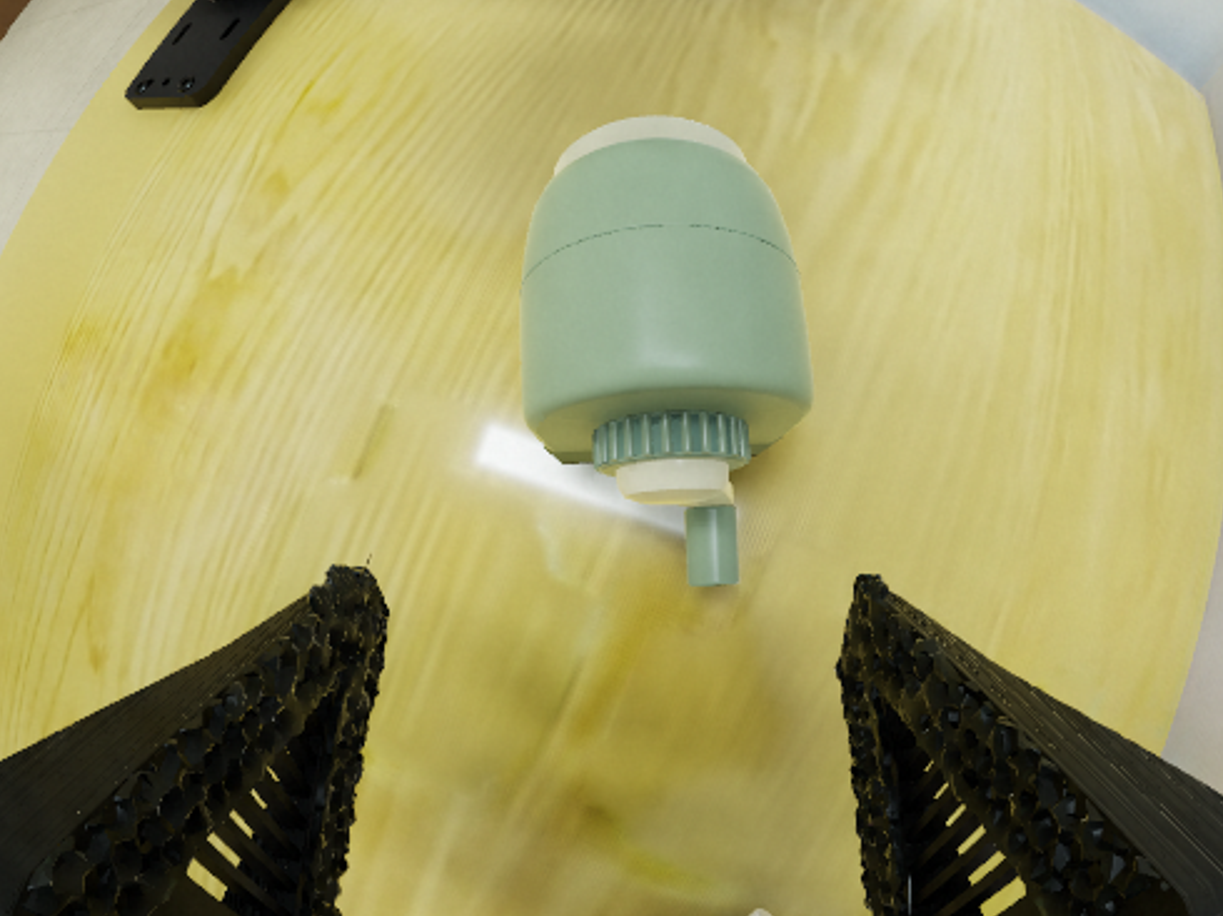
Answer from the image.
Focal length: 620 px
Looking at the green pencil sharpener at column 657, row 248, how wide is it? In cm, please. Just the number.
5.7
